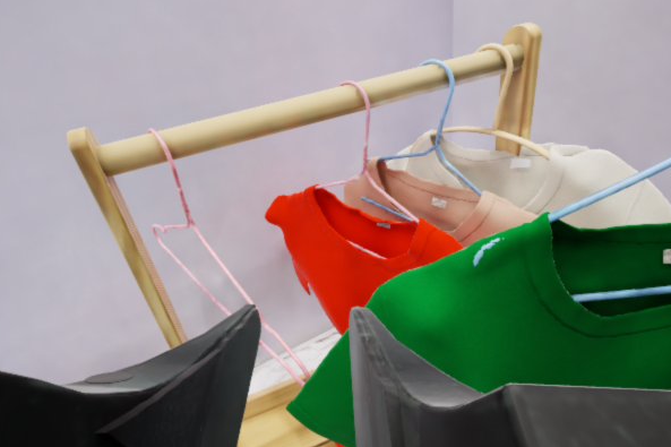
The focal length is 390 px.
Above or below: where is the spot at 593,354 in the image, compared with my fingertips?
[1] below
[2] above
1
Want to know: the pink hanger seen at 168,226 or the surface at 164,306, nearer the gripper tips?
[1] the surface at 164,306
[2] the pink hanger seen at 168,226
1
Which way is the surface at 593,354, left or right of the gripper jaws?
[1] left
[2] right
2
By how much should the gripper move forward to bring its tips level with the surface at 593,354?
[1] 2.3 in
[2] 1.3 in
1
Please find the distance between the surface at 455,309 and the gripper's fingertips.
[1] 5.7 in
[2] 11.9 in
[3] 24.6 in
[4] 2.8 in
1
